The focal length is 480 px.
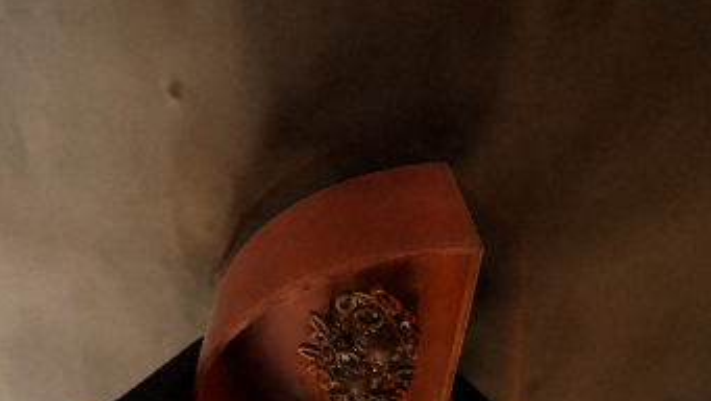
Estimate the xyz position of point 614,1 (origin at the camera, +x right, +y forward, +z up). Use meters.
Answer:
(0.039, 0.082, 0.031)

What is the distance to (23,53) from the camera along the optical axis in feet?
0.267

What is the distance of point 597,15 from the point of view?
83 millimetres

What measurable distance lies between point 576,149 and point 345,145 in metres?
0.042

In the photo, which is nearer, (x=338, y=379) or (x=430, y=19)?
(x=430, y=19)

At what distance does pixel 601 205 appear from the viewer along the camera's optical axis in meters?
0.102

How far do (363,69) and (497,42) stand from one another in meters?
0.022

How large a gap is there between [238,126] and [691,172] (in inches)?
3.33

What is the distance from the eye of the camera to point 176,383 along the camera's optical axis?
0.264ft

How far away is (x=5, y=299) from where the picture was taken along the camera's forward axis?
0.113 m

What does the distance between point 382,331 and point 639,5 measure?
0.236ft

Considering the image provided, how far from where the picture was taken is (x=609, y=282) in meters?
0.112

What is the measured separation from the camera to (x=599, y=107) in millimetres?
91

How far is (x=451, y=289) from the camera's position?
8.0 centimetres

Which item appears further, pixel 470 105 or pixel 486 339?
pixel 486 339

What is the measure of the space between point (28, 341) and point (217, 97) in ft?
0.302

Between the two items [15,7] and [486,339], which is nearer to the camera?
[15,7]

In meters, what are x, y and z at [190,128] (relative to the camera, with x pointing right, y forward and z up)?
(-0.032, 0.090, 0.014)

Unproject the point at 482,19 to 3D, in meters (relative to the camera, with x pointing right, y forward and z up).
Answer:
(0.020, 0.082, 0.029)

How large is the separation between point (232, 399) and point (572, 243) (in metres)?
0.086

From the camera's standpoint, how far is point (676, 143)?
9.5 cm
